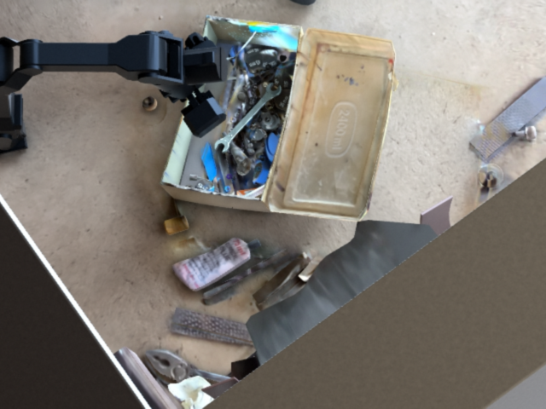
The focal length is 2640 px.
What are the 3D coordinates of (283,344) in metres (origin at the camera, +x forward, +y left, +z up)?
(4.078, -0.016, -0.217)

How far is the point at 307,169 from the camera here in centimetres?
441.5

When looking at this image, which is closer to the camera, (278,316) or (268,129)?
(278,316)

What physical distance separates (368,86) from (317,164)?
0.512 feet

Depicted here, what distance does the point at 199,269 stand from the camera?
4.474 metres

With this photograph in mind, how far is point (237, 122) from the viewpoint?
14.899ft

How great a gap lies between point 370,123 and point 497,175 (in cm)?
24.2

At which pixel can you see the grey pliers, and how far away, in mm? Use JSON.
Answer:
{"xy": [173, 365], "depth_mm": 4449}

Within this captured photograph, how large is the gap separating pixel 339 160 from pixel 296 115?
0.385 ft

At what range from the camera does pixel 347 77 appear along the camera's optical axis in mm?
4444

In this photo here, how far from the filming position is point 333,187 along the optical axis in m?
4.381

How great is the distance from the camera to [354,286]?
13.313 ft

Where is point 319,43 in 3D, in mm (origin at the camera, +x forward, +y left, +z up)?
(4474, -79, 273)

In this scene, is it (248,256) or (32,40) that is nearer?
(32,40)

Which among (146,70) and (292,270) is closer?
(146,70)

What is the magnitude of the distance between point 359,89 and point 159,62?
41.0cm

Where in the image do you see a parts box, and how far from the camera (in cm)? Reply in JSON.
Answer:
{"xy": [337, 83], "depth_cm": 444.8}

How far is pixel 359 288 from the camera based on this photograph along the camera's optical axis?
405.5 cm

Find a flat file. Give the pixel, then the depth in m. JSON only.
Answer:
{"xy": [213, 321], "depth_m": 4.465}

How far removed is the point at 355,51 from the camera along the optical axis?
445.1 cm
